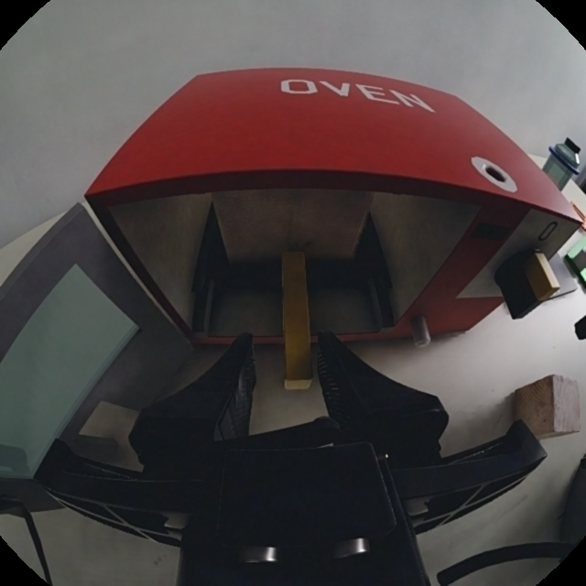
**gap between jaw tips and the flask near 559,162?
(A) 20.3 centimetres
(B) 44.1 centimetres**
(B)

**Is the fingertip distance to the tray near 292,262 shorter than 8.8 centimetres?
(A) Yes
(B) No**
(A)

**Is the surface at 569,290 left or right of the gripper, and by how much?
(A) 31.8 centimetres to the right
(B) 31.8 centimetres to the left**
(A)

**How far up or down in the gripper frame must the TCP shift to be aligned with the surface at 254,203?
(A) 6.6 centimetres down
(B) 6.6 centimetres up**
(B)

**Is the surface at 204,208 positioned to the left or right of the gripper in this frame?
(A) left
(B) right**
(A)

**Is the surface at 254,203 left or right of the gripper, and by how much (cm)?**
1.4 centimetres to the left.

